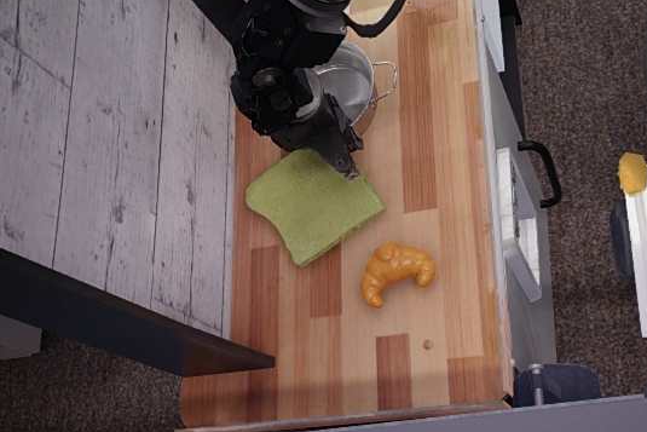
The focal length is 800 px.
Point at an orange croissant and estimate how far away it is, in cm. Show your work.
Location: (392, 270)
Edges: (360, 285), (429, 254)
Apparent size = sqrt((429 - 360)**2 + (285 - 254)**2) = 76 px
Physical size ~ 6.4 cm
Distance from the camera = focal length * physical size / apparent size = 800 * 6.4 / 76 = 67.4 cm
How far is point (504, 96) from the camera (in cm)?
89.5
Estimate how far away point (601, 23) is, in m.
1.284
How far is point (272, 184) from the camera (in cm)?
73.6
